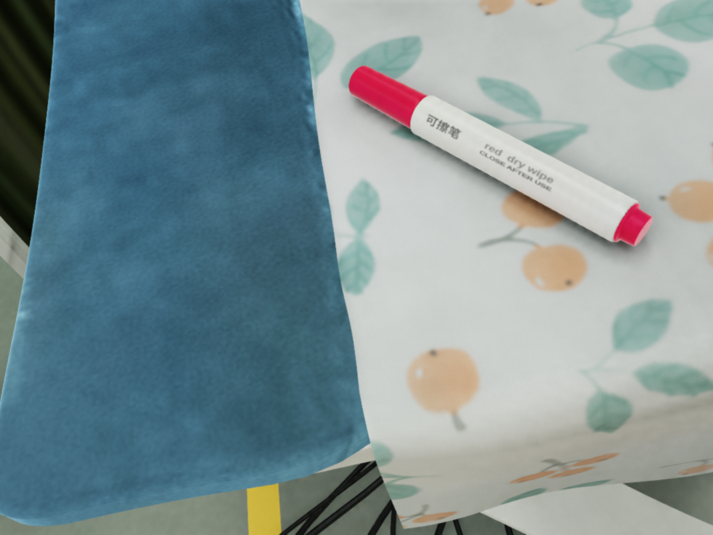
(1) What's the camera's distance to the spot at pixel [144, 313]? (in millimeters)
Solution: 282 millimetres
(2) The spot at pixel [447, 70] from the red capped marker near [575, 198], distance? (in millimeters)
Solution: 102 millimetres
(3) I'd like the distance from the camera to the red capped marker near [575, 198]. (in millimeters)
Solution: 263 millimetres
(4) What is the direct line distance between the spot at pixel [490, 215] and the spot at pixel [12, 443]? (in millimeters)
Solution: 200 millimetres
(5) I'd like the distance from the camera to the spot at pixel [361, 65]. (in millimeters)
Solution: 340 millimetres
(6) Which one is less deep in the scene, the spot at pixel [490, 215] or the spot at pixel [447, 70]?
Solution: the spot at pixel [490, 215]
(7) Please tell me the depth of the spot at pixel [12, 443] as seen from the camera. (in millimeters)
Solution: 259 millimetres
